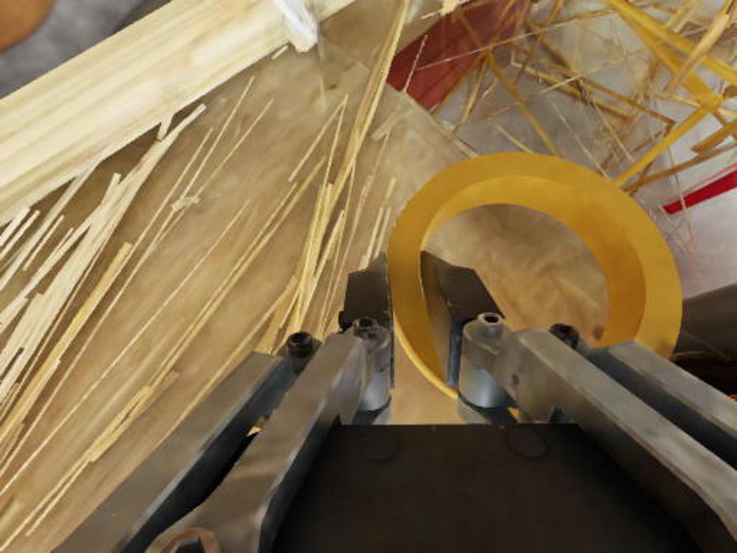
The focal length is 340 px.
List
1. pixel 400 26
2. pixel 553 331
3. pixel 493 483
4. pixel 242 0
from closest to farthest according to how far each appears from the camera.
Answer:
pixel 493 483
pixel 553 331
pixel 242 0
pixel 400 26

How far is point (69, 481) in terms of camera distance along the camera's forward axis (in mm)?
164

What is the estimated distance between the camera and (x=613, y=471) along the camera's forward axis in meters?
0.042

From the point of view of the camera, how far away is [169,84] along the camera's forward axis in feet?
0.717

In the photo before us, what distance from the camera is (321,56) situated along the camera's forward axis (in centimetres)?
24.8

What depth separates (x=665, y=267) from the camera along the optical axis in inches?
4.74

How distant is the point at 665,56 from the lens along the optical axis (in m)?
0.306

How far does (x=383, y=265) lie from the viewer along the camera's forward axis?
109 mm

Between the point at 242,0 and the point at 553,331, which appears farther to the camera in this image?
the point at 242,0

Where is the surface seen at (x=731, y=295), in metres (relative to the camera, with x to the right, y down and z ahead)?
(0.399, 0.021, 0.374)

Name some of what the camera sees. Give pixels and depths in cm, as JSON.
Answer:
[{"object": "sticks", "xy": [719, 25], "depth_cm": 21.4}, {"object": "yellow frames", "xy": [647, 22], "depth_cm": 26.8}]

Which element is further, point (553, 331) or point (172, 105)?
point (172, 105)

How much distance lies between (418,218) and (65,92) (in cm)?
22.0

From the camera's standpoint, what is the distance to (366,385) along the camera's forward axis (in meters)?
0.063

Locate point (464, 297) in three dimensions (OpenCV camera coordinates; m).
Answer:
(0.024, 0.005, 0.085)

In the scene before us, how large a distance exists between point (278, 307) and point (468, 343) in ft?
0.464

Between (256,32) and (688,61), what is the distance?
0.981 feet

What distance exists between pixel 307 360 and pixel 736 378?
1.752 feet
